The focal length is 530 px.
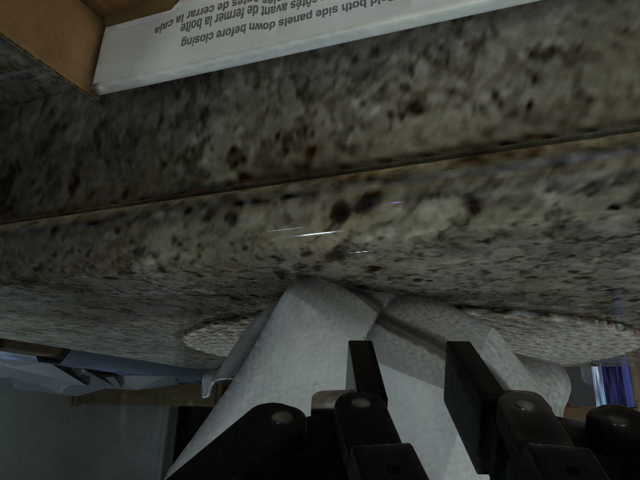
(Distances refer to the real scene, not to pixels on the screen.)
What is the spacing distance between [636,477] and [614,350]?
36.6 centimetres

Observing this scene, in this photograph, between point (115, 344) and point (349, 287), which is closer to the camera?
point (349, 287)

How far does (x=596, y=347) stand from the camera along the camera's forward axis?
415 mm

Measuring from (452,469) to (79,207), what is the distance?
22.2 centimetres

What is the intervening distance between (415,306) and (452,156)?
9.1 cm

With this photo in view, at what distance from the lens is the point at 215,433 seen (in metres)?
0.222

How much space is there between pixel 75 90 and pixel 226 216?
6.16 inches

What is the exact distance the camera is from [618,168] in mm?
172

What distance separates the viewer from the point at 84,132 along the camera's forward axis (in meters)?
0.296

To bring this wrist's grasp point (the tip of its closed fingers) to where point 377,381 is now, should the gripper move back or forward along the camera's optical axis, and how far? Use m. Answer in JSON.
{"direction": "back", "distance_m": 0.031}

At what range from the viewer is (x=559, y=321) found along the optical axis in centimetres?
31.6

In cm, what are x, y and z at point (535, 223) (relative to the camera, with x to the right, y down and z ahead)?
(7.5, -0.6, 18.3)

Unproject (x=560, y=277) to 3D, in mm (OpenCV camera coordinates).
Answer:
(109, 17, 238)

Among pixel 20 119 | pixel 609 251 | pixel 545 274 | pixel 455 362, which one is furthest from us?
pixel 20 119

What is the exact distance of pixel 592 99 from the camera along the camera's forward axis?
0.637 ft

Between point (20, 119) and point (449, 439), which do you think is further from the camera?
point (20, 119)

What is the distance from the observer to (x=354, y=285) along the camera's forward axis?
0.262m

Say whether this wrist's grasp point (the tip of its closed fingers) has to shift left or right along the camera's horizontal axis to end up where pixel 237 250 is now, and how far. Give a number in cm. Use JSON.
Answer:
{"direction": "left", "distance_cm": 6.3}

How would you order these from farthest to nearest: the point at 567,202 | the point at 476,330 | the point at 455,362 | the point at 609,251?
the point at 476,330, the point at 609,251, the point at 567,202, the point at 455,362

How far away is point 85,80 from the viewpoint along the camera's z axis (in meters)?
0.241

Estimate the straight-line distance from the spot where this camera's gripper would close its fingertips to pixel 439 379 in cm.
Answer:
7.2

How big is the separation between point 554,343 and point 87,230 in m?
0.334

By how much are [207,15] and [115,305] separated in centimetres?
18.8

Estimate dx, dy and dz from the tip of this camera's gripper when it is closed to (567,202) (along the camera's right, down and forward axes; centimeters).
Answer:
(5.5, -5.4, 0.8)

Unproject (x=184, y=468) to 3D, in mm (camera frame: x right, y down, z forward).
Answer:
(-25, 43, 99)

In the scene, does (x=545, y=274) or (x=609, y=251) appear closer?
(x=609, y=251)

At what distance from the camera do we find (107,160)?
282 millimetres
